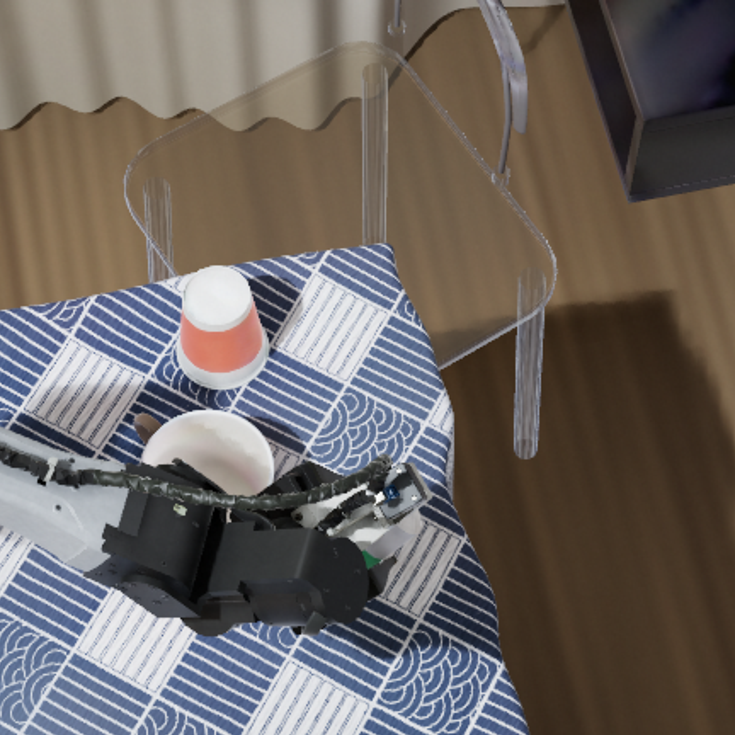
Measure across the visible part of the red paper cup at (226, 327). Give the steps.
Physical size ≈ 6.9 cm
Endpoints: (180, 327), (263, 327)
Size in the image = 263 - 180 = 83 px
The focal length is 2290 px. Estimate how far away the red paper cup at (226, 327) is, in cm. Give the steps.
Depth = focal length * physical size / size in the image = 2290 * 6.9 / 83 = 190.4 cm
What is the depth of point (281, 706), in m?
1.763
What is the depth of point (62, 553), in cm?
145.6
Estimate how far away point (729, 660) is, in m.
2.591
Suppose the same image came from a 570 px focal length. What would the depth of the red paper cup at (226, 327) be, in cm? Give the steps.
Depth = focal length * physical size / size in the image = 570 * 6.9 / 83 = 47.4 cm
